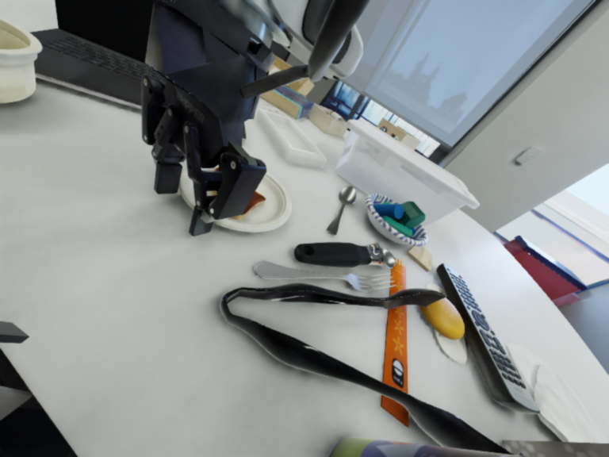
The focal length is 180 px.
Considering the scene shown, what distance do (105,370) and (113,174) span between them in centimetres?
20.0

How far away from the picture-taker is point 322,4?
101 millimetres

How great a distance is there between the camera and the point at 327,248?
24.2 centimetres

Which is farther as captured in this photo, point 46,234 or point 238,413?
point 46,234

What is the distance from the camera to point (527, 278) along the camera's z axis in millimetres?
595

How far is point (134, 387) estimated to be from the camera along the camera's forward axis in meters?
0.114

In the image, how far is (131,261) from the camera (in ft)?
0.519

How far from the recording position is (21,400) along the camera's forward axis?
103 mm

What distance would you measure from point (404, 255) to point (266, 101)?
71.0 cm

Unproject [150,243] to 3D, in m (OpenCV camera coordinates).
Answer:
(-0.146, 0.015, 0.174)

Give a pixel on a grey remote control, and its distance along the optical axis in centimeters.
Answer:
[495,377], 22.0 centimeters

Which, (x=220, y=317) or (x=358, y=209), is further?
(x=358, y=209)

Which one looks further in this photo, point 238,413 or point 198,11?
point 238,413

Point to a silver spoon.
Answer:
[350,195]

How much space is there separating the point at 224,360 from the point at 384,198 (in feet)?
1.370

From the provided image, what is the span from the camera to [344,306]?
8.66 inches

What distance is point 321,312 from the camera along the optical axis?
0.202 m

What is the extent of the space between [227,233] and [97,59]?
447mm

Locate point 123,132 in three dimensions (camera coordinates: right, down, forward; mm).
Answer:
(-256, -136, 260)
